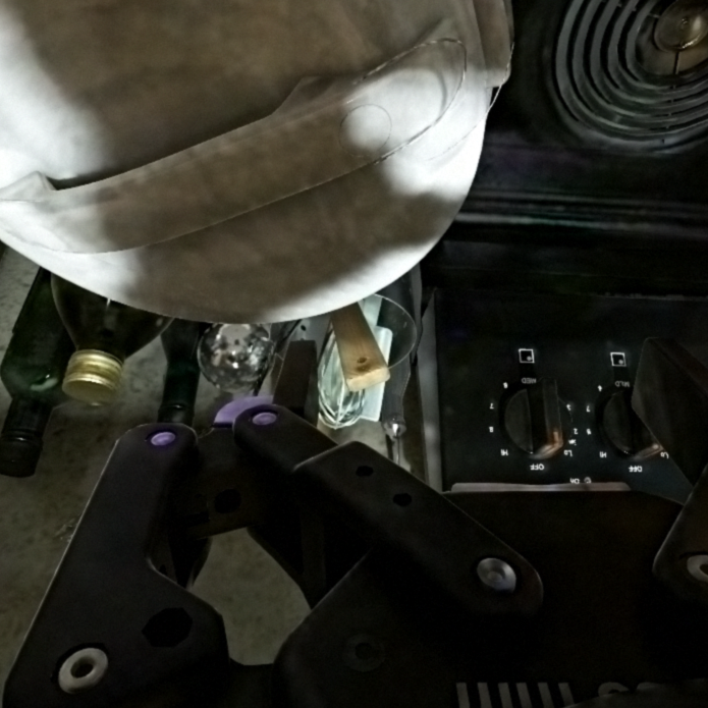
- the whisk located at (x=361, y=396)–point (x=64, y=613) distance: 40.2 centimetres
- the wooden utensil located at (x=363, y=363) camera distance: 35.9 centimetres
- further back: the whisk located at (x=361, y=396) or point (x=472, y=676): the whisk located at (x=361, y=396)
